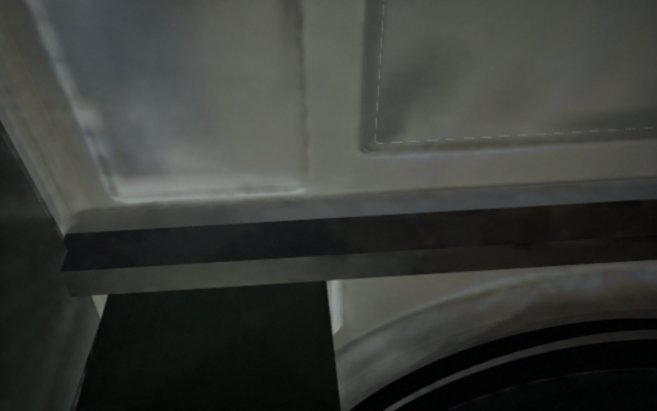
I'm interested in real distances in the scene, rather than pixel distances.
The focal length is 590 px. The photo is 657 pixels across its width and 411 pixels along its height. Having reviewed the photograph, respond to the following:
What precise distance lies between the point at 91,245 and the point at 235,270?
79 millimetres

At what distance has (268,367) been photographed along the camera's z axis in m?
0.292

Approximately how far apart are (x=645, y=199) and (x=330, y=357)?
0.650 feet

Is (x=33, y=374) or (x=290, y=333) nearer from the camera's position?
(x=33, y=374)

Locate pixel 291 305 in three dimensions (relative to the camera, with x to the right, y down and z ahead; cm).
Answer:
(-2.1, 5.5, 32.4)

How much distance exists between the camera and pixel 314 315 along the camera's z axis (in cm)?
31.8

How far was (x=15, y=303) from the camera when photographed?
249mm

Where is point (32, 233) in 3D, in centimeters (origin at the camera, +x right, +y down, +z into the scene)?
(-13.5, 1.3, 26.9)

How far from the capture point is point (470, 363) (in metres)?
0.400

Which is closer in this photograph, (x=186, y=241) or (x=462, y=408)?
(x=186, y=241)

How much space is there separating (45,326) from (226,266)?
0.288 ft

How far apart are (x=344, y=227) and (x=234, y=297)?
0.073m

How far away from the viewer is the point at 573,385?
14.42 inches

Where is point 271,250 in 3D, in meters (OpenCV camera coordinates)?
(-0.030, 0.023, 0.306)

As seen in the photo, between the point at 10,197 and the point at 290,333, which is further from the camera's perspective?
the point at 290,333

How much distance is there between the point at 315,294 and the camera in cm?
33.0

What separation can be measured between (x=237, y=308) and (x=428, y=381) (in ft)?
0.529

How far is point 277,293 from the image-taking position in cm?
33.1

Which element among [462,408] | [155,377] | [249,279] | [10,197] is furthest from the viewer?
[462,408]

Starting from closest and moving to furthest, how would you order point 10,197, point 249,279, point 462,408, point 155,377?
point 10,197 → point 155,377 → point 249,279 → point 462,408

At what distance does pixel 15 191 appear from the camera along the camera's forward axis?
0.256m

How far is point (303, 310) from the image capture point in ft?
1.052

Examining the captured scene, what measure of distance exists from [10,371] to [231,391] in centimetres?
9.5
